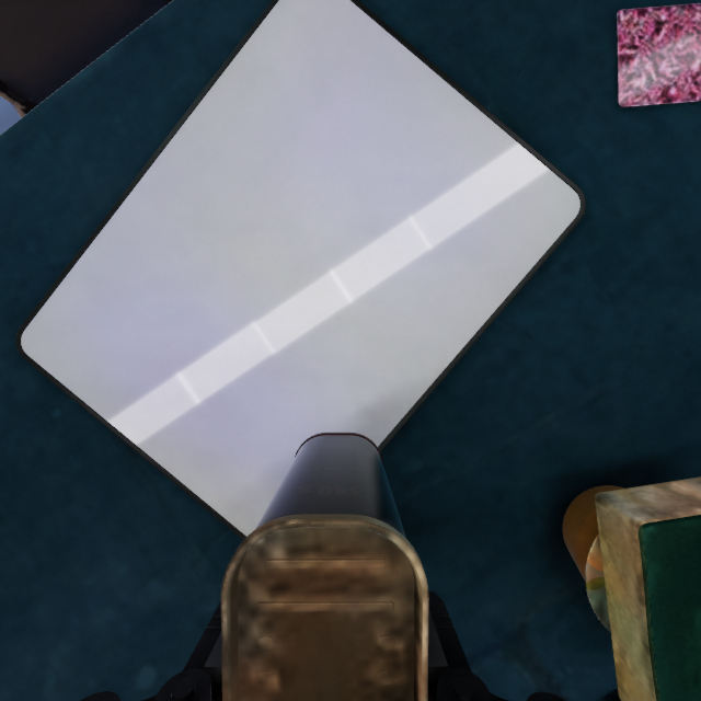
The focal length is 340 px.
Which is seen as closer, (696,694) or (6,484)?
(696,694)

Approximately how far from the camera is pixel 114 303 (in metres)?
0.219

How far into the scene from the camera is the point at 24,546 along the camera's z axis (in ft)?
0.768

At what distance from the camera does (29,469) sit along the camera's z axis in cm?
23.1

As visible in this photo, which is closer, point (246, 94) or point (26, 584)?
point (246, 94)

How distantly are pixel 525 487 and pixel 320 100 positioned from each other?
0.902ft

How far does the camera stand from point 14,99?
332mm

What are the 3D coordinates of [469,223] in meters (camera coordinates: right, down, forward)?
(0.073, -0.077, 0.210)

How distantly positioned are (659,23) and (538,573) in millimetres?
347

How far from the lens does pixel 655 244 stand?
212mm

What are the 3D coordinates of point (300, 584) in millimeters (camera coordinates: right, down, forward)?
(-12, 58, 86)

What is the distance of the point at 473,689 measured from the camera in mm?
79

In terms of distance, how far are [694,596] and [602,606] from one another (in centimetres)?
4.4

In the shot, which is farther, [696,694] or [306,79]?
[306,79]

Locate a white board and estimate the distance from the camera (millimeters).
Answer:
[387,239], 212 millimeters

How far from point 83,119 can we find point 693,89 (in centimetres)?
37.6

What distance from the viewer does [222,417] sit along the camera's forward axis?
0.723 feet

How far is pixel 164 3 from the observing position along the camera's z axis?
336 millimetres
